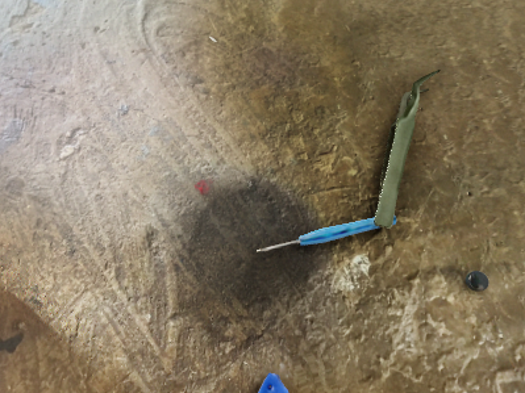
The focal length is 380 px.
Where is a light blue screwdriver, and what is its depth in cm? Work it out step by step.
Pixel: (365, 226)
Edges: (256, 252), (373, 223)
Size in the image = √((373 - 256)² + (252 - 223)²) = 121 px
True size ≈ 6.6 cm
Depth = focal length × true size / size in the image = 380 × 6.6 / 121 = 20.7 cm
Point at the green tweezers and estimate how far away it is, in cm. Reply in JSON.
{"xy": [403, 121], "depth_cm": 22.2}
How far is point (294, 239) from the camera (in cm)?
21.1
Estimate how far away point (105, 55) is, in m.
0.264
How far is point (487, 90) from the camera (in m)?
0.245
